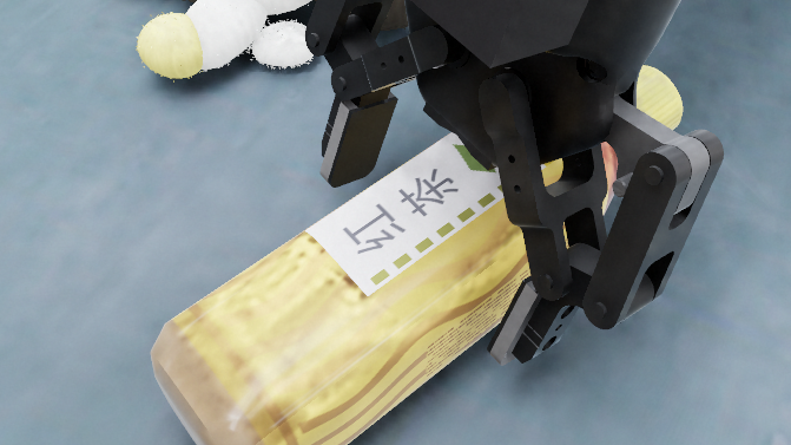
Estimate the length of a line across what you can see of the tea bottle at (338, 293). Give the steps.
Real size ≈ 6.5 cm
Endpoints: (298, 233), (407, 396)
Size in pixels = √((407 − 298)² + (396 − 233)²) = 196 px
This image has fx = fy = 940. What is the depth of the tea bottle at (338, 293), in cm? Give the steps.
Depth = focal length × real size / size in pixels = 940 × 6.5 / 196 = 31.2 cm
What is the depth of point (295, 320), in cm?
28.7
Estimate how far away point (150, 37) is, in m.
0.396
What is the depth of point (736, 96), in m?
0.419
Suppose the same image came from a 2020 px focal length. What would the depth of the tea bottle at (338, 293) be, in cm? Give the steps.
Depth = focal length × real size / size in pixels = 2020 × 6.5 / 196 = 67.0 cm
